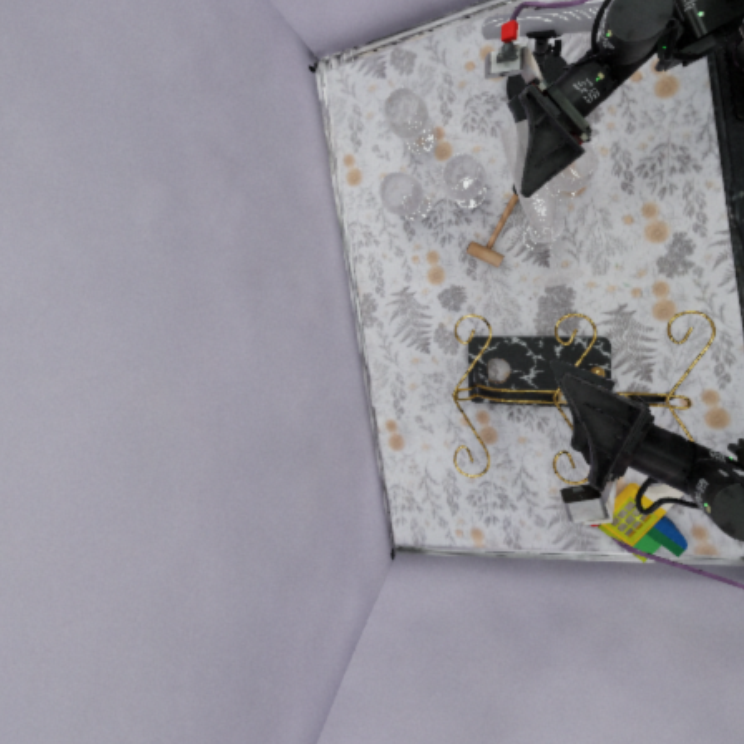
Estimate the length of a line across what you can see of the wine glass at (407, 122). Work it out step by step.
Physical span: about 7.3 cm
Opposite edges: (391, 131), (428, 112)
Span in pixels = sqrt((428 - 391)^2 + (131 - 112)^2) = 42 px
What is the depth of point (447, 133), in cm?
99.2
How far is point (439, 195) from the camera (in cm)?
100.6
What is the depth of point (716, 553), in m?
0.875
